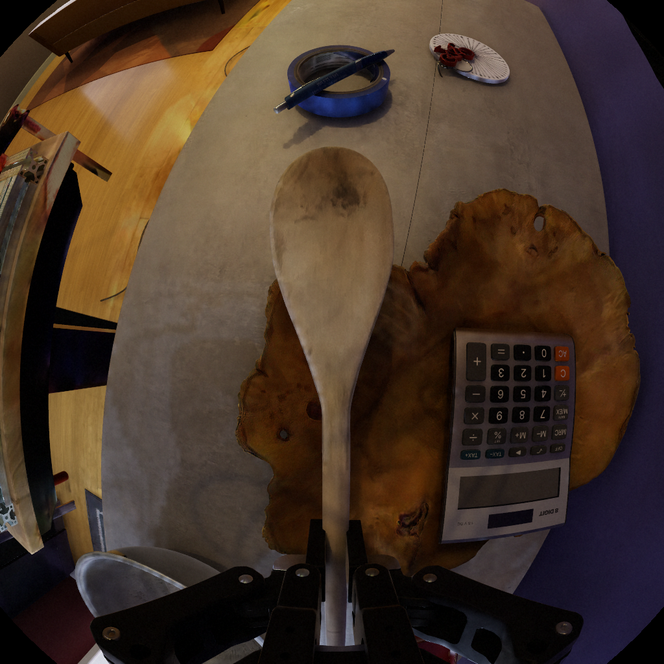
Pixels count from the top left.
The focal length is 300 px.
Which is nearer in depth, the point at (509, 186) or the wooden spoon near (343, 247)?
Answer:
The wooden spoon near (343, 247).
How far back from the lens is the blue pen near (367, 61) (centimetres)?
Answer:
18.7 centimetres.
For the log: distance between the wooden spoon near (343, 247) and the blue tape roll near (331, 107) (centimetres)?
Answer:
18.2 centimetres.
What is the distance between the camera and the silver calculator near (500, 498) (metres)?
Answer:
0.152 metres.
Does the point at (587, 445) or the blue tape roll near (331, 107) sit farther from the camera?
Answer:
The blue tape roll near (331, 107).
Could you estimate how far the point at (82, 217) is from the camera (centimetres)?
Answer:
103.1 centimetres.
